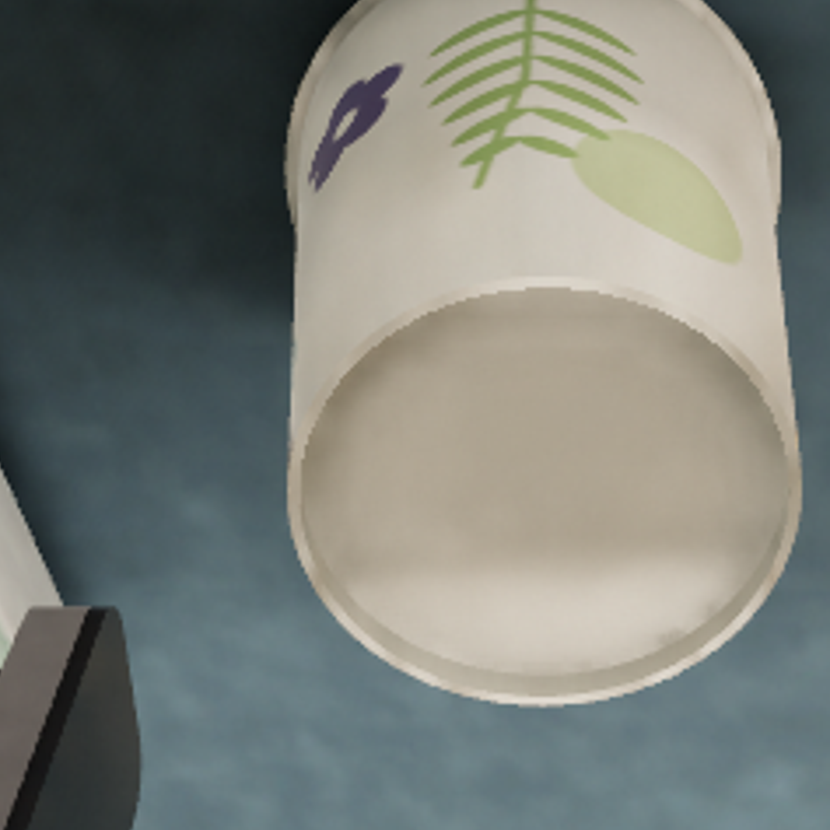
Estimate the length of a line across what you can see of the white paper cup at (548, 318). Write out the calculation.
Real span ≈ 5.2 cm
Opposite edges: (294, 318), (783, 318)
Span in pixels = 783 − 294 = 489 px
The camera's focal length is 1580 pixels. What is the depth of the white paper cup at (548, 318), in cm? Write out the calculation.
Depth = focal length × real span / span in pixels = 1580 × 5.2 / 489 = 16.8 cm
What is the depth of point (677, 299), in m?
0.15
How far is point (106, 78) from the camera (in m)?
0.23
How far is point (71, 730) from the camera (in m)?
0.12
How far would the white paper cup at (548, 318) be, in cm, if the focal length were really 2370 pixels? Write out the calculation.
Depth = focal length × real span / span in pixels = 2370 × 5.2 / 489 = 25.2 cm
